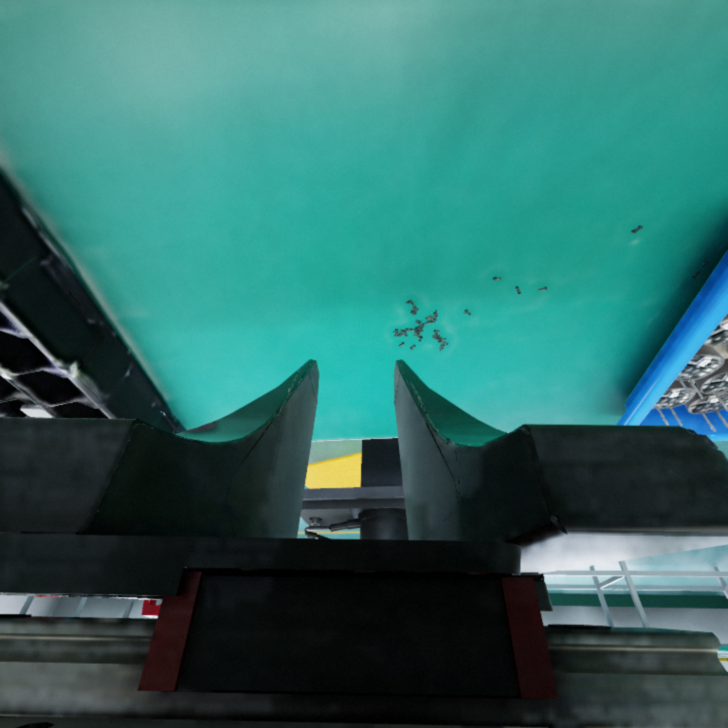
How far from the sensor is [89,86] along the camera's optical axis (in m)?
0.13

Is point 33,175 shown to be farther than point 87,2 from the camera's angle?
Yes

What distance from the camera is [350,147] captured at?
0.14 meters

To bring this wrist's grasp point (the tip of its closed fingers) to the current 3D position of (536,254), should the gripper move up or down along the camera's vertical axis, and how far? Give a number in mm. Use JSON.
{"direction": "up", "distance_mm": 51}

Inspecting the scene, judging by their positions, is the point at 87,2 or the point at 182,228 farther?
the point at 182,228

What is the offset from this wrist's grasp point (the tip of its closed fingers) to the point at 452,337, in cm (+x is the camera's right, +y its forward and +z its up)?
(5.9, 7.6, 1.3)

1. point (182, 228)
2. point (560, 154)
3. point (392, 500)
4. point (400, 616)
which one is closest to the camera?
point (400, 616)

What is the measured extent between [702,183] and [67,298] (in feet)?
1.00

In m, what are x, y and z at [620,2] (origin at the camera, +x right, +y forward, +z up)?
(0.078, 0.109, 0.110)

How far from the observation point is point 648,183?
149mm

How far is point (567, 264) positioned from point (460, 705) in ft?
0.64

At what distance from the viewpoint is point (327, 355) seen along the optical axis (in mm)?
239

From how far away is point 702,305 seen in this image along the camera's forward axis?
0.17m

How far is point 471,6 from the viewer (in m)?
0.11

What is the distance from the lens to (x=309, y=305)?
0.21 m

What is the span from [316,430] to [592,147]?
26.3 cm

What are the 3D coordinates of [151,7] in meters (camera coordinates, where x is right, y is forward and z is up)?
(-0.067, 0.113, 0.113)

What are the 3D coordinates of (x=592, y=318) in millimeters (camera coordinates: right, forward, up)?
(132, 207, 26)

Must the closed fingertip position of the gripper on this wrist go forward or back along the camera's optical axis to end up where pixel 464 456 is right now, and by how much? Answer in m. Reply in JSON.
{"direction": "back", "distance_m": 0.090}

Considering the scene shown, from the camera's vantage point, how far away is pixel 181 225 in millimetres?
170

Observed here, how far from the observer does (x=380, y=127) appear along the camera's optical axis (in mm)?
137

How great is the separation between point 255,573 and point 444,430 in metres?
0.05

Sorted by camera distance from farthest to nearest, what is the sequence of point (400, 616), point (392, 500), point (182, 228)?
point (392, 500), point (182, 228), point (400, 616)

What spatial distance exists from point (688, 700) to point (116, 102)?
0.20 meters

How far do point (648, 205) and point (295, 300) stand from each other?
17.3cm

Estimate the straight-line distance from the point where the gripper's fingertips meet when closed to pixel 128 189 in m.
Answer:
0.12

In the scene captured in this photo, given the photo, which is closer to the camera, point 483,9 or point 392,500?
point 483,9
